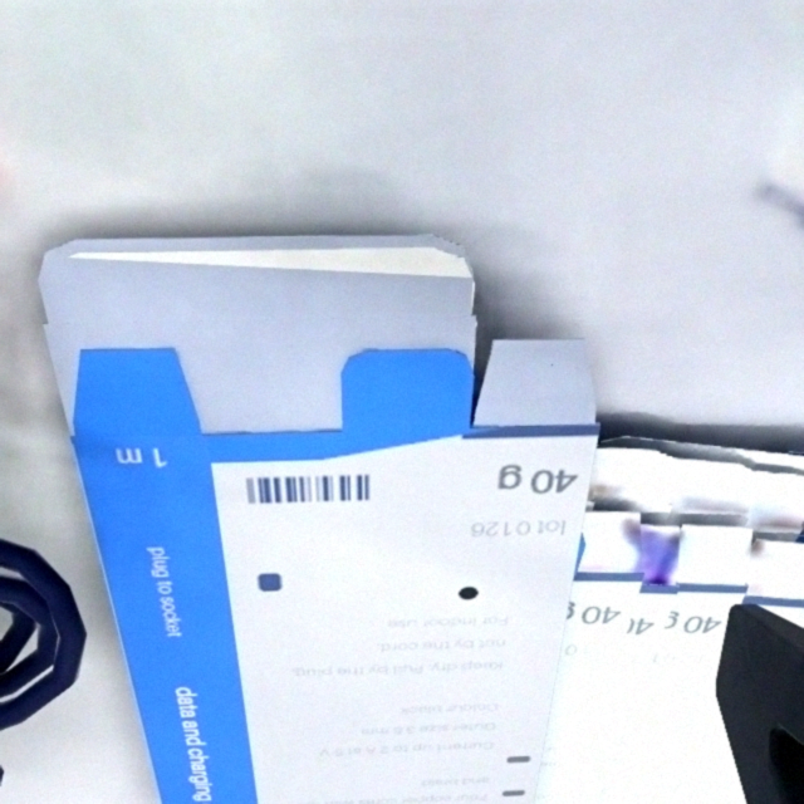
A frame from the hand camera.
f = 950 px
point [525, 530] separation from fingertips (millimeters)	56
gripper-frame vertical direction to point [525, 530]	down
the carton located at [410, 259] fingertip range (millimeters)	54
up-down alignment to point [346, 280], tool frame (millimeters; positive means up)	35
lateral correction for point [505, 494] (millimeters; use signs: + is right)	25
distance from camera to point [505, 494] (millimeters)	159
